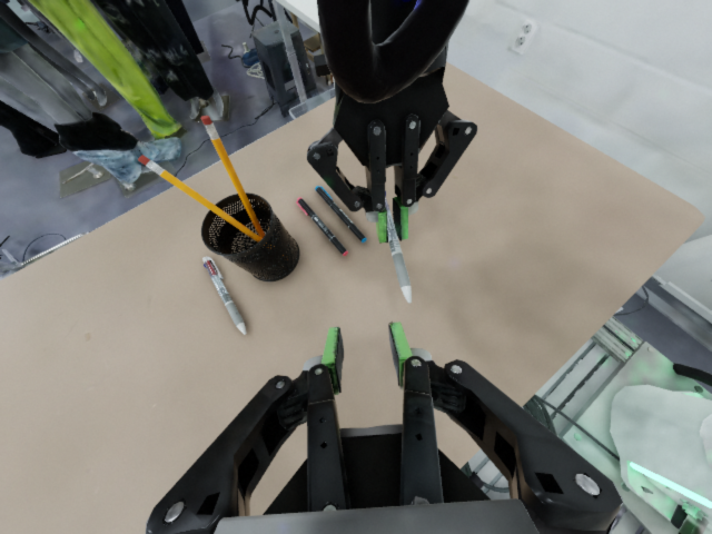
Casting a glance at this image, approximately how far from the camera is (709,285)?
95.0 cm

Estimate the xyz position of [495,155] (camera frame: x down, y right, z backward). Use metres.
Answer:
(-0.198, 0.248, -0.373)

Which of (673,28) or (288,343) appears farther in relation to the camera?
(673,28)

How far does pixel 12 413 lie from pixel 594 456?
821 millimetres

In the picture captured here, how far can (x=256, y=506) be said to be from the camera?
22.5 centimetres

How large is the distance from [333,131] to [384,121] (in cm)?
3.8

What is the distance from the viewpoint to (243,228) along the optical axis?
263 mm

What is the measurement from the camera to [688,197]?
0.949 m

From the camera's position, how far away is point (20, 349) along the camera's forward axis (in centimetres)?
30.2

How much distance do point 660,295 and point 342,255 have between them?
1.816 meters

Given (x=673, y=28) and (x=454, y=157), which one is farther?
(x=673, y=28)

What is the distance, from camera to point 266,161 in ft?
1.315

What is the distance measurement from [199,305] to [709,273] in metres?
1.894

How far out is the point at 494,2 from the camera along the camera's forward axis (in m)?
1.060

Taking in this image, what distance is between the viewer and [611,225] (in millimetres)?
313

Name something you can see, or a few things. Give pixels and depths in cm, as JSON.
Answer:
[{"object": "yellow pencil", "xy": [243, 228], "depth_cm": 26.3}, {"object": "yellow writing utensil", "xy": [228, 164], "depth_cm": 21.2}, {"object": "black mesh pen holder", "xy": [263, 270], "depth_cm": 27.6}]

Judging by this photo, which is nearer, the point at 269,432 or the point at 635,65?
the point at 269,432

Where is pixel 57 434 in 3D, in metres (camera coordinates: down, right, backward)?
(0.208, -0.371, -0.261)
